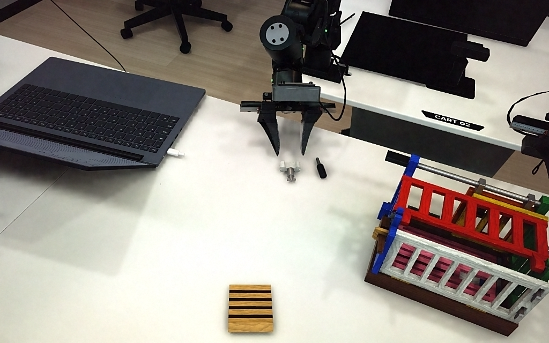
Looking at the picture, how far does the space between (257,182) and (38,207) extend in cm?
33.8

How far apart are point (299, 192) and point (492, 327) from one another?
0.336 m

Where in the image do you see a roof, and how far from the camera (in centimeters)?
(540, 255), 52.1 centimeters

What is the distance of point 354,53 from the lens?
3.513ft

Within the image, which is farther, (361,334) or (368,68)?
(368,68)

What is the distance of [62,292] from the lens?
0.564 metres

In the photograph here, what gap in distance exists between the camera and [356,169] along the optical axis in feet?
2.567

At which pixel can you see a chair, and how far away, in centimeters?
(179,21), 246.8 centimeters

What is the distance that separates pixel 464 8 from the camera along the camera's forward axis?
1.149 metres

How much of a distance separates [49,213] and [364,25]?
2.981ft

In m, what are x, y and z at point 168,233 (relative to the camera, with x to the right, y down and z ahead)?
(-0.157, 0.092, 0.645)

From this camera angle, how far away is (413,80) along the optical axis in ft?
3.296

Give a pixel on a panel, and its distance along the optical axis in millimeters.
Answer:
(422,281), 573 millimeters

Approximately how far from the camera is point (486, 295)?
23.67 inches

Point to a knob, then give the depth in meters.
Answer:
[284,165], 0.747 meters

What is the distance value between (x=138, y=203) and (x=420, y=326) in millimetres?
446

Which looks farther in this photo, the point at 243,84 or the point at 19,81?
the point at 243,84

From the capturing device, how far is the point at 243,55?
2491 millimetres

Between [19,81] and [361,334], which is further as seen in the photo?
[19,81]

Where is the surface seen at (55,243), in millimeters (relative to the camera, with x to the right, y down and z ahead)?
(-309, 102, 616)

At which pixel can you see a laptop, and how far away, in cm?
(88, 129), 77.2 cm

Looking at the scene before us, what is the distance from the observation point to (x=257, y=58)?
2484 mm
